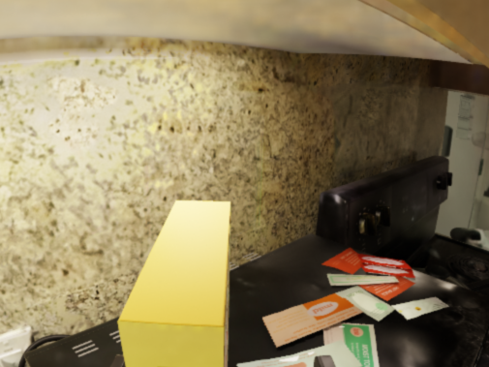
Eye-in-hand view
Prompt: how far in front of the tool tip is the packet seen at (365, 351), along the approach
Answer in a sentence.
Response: Along the tool axis, the packet seen at (365, 351) sits beyond the tool tip by 13.6 centimeters.

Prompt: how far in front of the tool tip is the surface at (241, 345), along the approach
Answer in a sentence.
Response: Along the tool axis, the surface at (241, 345) sits beyond the tool tip by 15.3 centimeters.

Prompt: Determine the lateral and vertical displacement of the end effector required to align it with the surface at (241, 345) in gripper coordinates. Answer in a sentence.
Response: To center the surface at (241, 345) on the tool axis, the gripper moves 1.4 centimeters to the right and 9.2 centimeters down.

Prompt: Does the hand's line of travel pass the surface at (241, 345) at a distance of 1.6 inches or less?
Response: No.

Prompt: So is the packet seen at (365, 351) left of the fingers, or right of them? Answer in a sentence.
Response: Relative to my fingers, the packet seen at (365, 351) is on my right.

